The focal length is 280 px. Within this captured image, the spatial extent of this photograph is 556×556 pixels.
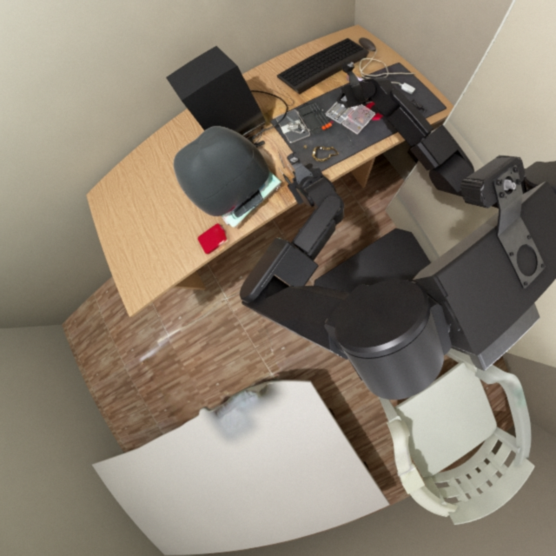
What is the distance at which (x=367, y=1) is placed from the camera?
2.152 ft

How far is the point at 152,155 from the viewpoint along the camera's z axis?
92.2cm

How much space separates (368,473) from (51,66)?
2013 millimetres

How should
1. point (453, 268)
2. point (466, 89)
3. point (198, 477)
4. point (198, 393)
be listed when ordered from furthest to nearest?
point (198, 393) > point (198, 477) > point (466, 89) > point (453, 268)

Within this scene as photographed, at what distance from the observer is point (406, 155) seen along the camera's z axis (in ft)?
4.29

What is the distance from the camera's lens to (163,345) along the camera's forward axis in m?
1.70

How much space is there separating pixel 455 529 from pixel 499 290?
1667 mm

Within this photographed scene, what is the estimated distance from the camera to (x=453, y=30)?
482mm

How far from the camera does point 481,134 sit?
50.8 centimetres

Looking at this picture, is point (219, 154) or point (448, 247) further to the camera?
point (448, 247)

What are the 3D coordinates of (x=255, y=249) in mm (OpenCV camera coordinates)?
(-132, -168, 1637)

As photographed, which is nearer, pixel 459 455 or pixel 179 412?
pixel 459 455

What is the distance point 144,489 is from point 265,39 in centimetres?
245.3

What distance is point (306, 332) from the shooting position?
16.94 inches

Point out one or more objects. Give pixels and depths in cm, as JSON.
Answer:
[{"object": "black screwdriver case", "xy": [305, 112], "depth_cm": 82.5}, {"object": "white plastic chair", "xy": [459, 421], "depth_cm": 97.7}, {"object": "red case", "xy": [210, 240], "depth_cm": 83.1}, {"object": "black desk mat", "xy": [372, 135], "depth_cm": 78.4}, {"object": "clear plastic case", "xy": [352, 120], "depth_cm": 79.2}, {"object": "large dark-grey rounded form", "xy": [208, 170], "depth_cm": 63.1}]

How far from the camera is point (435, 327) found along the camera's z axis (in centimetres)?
28.5

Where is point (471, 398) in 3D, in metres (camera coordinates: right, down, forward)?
(0.896, 0.558, 0.976)

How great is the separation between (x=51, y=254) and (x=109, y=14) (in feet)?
4.02
